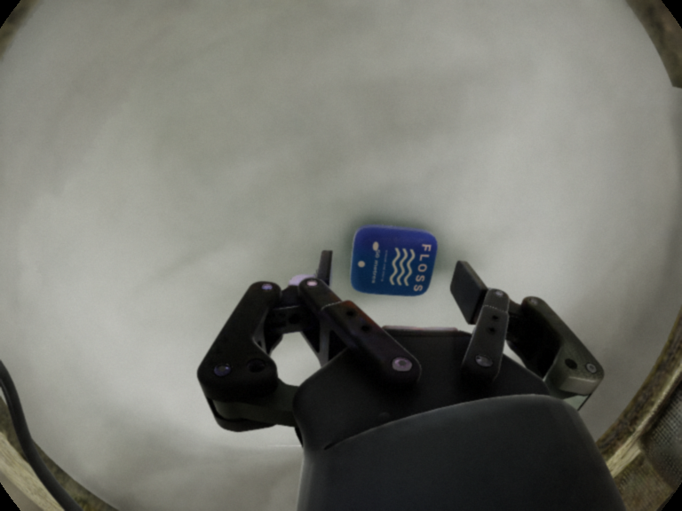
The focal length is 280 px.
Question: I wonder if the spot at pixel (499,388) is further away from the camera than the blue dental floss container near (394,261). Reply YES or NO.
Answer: NO

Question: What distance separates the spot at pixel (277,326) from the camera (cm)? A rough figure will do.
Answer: 12 cm

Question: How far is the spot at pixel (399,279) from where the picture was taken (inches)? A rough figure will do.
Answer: 7 in

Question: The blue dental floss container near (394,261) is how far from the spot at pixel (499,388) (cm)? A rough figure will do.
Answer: 11 cm

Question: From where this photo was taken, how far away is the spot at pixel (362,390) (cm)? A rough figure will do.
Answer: 7 cm

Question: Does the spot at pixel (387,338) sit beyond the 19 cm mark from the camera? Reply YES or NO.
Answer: NO

